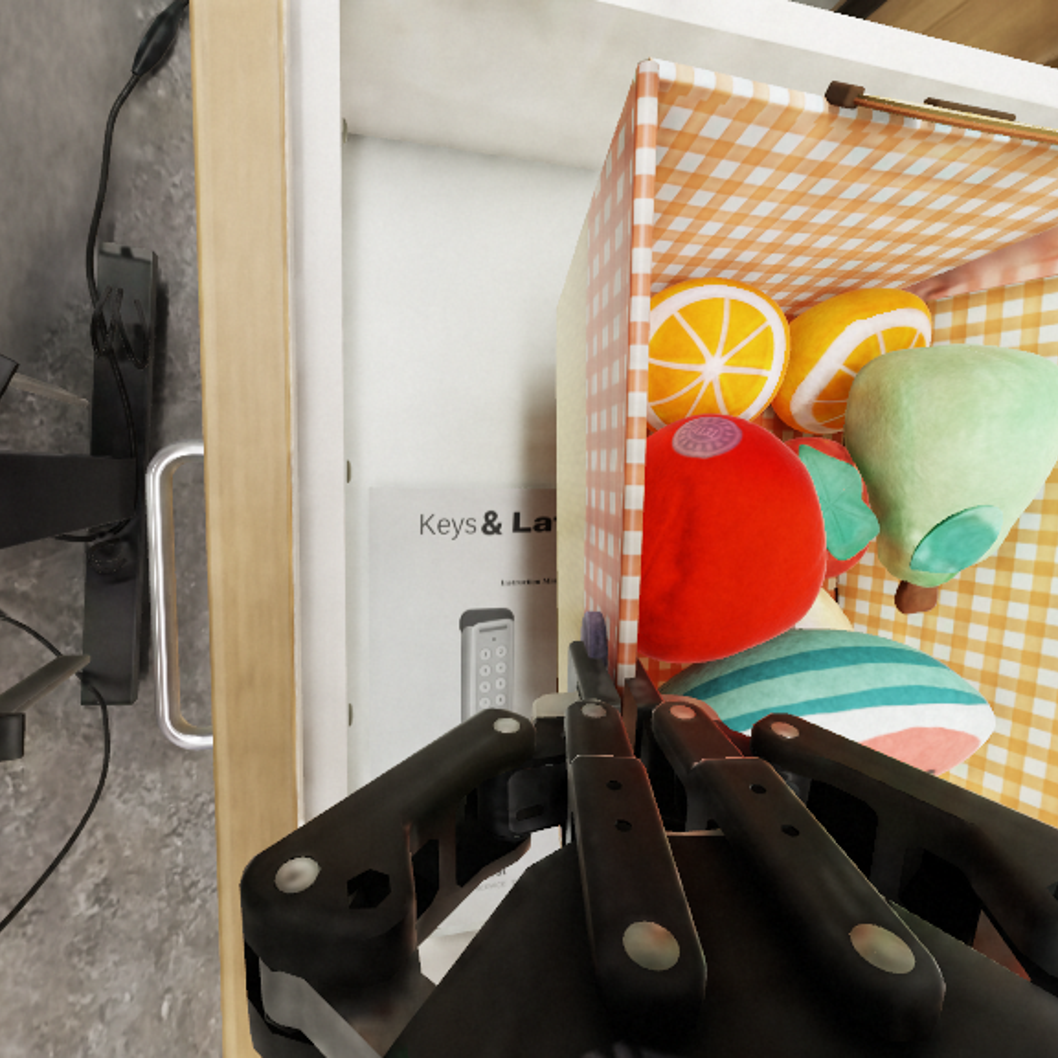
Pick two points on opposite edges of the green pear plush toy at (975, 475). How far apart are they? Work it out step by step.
Actual size ≈ 7.1 cm
Endpoints: (937, 345), (997, 549)
Size in pixels = √((997 − 937)² + (549 − 345)²) = 213 px
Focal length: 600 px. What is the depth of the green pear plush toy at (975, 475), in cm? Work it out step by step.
Depth = focal length × actual size ÷ size in pixels = 600 × 7.1 ÷ 213 = 20.0 cm
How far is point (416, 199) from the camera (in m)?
0.26
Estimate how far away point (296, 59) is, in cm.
15.8
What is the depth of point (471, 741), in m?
0.11
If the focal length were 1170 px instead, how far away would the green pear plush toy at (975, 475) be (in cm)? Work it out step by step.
Depth = focal length × actual size ÷ size in pixels = 1170 × 7.1 ÷ 213 = 39.0 cm
